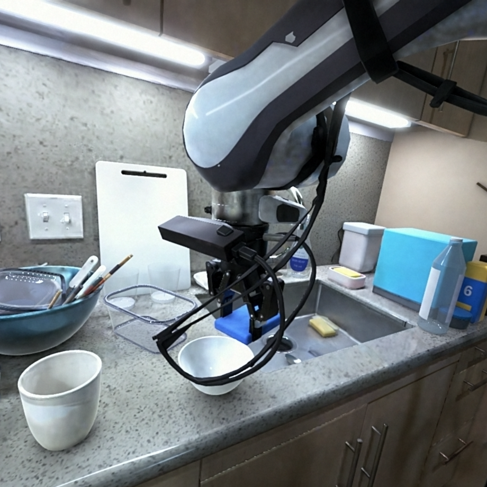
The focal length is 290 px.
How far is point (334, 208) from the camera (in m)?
1.27
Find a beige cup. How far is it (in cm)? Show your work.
Location: (69, 383)
Edge pixels: (54, 354), (77, 444)
Span in the image = sqrt((77 - 54)**2 + (444 - 354)**2) = 93 px
Physical span ~ 12.0 cm
Distance = focal length * physical span / span in the image = 290 * 12.0 / 93 = 37.4 cm
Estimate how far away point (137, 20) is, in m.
0.49
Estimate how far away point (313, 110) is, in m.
0.20
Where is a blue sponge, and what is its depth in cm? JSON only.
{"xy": [234, 328], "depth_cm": 43.8}
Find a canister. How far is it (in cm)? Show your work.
Location: (355, 240)
Edge pixels: (342, 243), (378, 251)
Span in the image = sqrt((378 - 342)**2 + (251 - 243)**2) = 37 px
Physical span ~ 16.0 cm
Distance = focal length * physical span / span in the image = 290 * 16.0 / 37 = 125.4 cm
